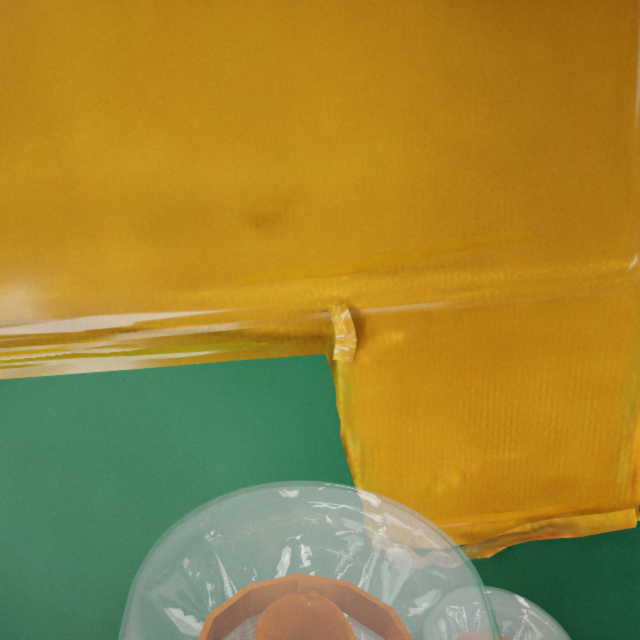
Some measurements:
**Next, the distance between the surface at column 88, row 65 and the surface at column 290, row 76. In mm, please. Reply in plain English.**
As the crow flies, the surface at column 88, row 65 to the surface at column 290, row 76 is 69 millimetres.

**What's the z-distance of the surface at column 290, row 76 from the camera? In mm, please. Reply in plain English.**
From the viewpoint of this photo, the surface at column 290, row 76 is 208 millimetres away.

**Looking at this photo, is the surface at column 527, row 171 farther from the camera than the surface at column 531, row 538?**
no

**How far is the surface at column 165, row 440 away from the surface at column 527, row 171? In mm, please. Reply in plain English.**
The surface at column 527, row 171 lies at a distance from the surface at column 165, row 440 of about 182 millimetres.

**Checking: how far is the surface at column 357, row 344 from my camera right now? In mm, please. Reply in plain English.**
The surface at column 357, row 344 appears at a camera distance of 246 millimetres.

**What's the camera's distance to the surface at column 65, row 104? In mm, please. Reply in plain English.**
The camera is separated from the surface at column 65, row 104 by 214 millimetres.

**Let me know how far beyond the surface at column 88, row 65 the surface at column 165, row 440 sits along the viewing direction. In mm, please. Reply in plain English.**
Compared with the surface at column 88, row 65, the surface at column 165, row 440 is farther from the lens by 56 millimetres.

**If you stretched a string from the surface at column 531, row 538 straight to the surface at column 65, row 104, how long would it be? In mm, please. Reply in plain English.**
Taking depth into account, the surface at column 531, row 538 and the surface at column 65, row 104 are 258 millimetres apart.

